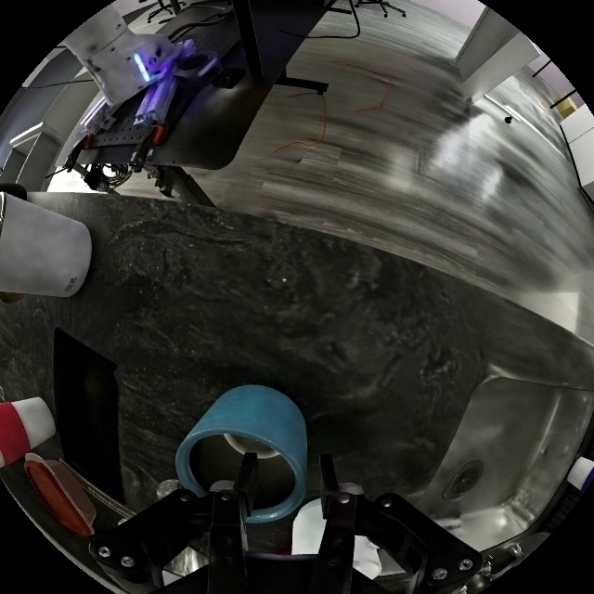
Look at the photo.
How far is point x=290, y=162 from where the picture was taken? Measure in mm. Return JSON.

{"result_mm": 1090}

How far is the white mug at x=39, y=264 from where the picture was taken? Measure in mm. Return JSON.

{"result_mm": 129}

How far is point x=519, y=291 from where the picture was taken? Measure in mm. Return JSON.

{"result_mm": 1043}

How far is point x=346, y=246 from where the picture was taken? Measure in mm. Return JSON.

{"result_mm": 200}

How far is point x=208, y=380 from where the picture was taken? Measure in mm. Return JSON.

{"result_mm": 196}

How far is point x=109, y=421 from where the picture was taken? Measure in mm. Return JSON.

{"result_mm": 363}

